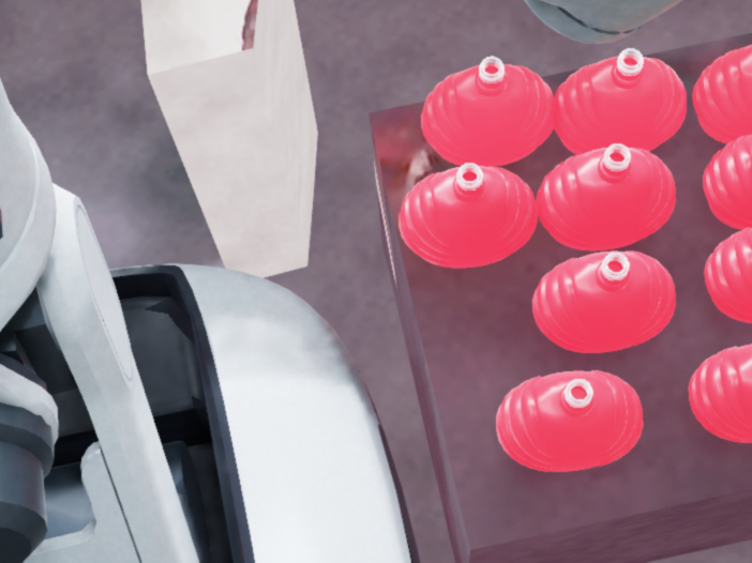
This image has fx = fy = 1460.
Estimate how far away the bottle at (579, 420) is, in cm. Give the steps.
Physical size ~ 13.5 cm
Opposite edges: (495, 424), (642, 418)
Size in pixels = sqrt((642 - 495)**2 + (424 - 418)**2) = 147 px
Distance = focal length * physical size / size in pixels = 1460 * 13.5 / 147 = 134.1 cm
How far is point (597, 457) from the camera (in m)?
1.346
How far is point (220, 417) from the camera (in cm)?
148.4
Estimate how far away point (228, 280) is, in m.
1.572
